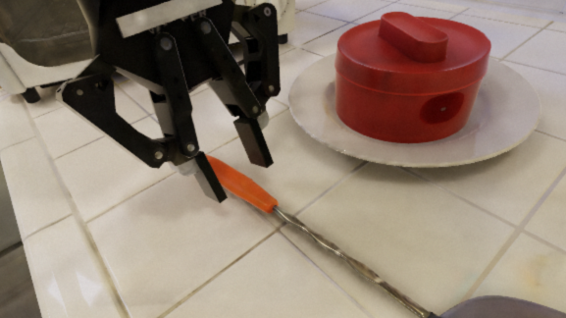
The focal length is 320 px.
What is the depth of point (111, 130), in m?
0.16
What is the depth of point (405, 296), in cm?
17.6
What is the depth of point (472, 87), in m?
0.24
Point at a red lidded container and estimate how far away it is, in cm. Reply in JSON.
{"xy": [438, 72], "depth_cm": 22.2}
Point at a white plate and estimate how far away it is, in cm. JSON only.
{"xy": [505, 118], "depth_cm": 25.7}
